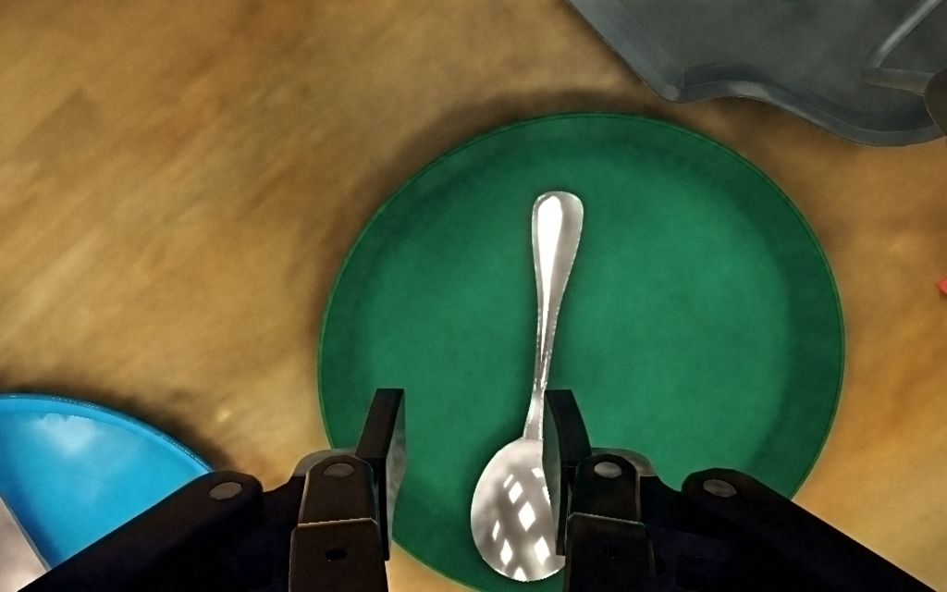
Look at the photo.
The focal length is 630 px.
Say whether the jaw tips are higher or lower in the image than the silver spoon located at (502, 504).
The jaw tips are higher in the image.
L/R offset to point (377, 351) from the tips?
About 1.4 inches left.
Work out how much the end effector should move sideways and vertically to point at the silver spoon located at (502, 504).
Shift it 0.5 inches right and 2.9 inches down.
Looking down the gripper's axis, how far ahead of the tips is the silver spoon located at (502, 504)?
About 2.9 inches.
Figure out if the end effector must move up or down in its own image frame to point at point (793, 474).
The answer is down.
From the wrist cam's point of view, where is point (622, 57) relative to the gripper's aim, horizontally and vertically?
Adjust 1.8 inches right and 3.6 inches up.
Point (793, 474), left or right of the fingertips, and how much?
Just about 4.7 inches right.
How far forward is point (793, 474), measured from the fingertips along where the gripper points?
Approximately 2.5 inches.
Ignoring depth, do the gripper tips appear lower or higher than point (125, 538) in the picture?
In the picture, the gripper tips appear higher than point (125, 538).
